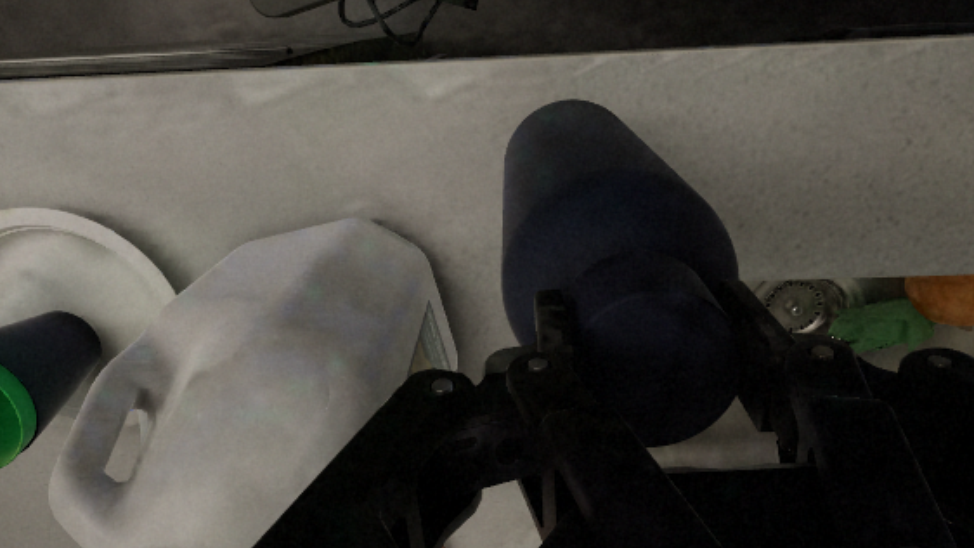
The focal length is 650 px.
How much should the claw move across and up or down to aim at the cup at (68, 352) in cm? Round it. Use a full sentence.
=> Lining the jaws up with the cup at (68, 352) requires a translation of 33 centimeters to the left and 13 centimeters down.
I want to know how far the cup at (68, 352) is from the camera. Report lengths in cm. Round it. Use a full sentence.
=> Looking through the camera, the cup at (68, 352) is about 43 centimeters away.
